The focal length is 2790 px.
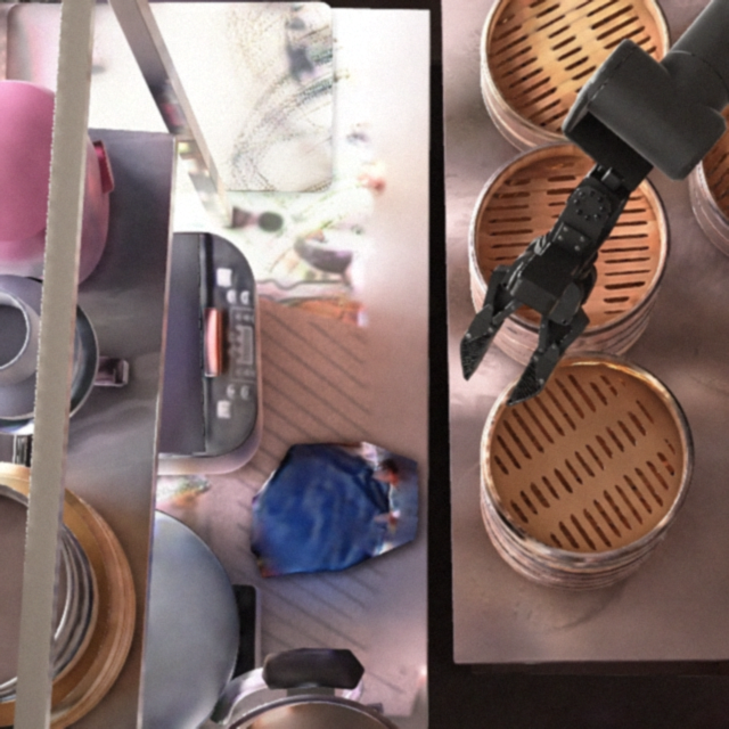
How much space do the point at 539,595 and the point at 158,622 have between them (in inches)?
16.93

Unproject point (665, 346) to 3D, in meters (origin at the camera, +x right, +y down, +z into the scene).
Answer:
(0.341, -0.020, 3.150)

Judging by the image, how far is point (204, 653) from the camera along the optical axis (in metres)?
3.147

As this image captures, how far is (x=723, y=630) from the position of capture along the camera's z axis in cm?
309.8

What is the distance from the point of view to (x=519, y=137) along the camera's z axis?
3132 mm

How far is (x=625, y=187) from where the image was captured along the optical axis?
2.566 metres

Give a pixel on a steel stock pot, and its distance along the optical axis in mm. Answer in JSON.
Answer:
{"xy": [317, 663], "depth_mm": 3012}

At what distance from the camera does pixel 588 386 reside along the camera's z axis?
280.3cm

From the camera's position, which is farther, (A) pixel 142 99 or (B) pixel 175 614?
(A) pixel 142 99

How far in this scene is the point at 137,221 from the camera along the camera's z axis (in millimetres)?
2872

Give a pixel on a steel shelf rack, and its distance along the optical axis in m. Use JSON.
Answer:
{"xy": [119, 420], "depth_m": 2.841}

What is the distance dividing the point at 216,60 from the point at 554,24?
0.460 meters

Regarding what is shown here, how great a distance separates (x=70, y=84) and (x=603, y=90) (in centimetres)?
56.5

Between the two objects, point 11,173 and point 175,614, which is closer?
point 11,173

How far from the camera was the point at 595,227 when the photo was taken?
2573mm

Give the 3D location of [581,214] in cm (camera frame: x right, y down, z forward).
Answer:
(20.0, -13.8, 257.2)

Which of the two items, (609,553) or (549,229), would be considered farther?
(549,229)

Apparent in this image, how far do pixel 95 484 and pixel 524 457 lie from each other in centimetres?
43.7

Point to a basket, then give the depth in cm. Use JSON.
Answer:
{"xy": [499, 99], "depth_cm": 307.6}

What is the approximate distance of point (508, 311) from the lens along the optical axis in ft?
8.810
